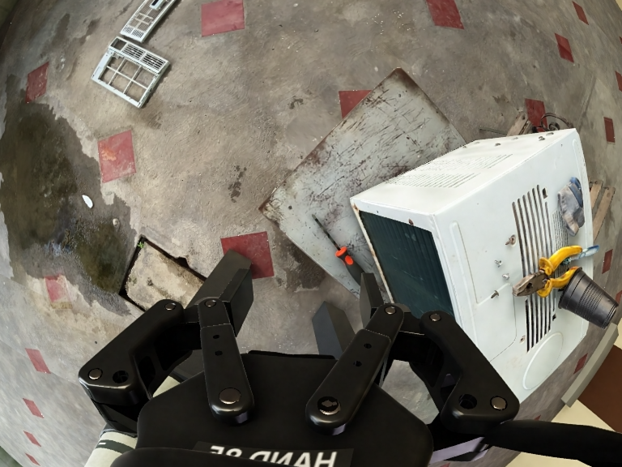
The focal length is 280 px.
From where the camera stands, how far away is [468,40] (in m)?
1.280

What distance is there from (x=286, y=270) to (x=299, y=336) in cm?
39.7

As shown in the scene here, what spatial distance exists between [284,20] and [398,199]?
4.476ft

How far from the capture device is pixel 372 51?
1.266 metres

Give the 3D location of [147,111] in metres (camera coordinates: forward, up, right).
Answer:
(1.204, 0.635, -0.850)

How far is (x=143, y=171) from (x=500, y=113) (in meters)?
2.116

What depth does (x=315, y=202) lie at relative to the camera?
0.579 m

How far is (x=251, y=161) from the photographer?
1.316 meters

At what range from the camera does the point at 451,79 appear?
132.8 cm

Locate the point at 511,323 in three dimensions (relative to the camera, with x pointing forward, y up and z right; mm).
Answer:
(314, -126, 283)

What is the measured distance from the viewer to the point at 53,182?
119.4 centimetres

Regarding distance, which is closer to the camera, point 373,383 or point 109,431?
point 373,383

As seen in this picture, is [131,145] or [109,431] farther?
[131,145]

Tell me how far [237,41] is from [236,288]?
150.4cm

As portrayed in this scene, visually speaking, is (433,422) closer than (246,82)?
Yes

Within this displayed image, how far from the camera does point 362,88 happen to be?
4.280ft

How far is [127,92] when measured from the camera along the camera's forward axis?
45.82 inches
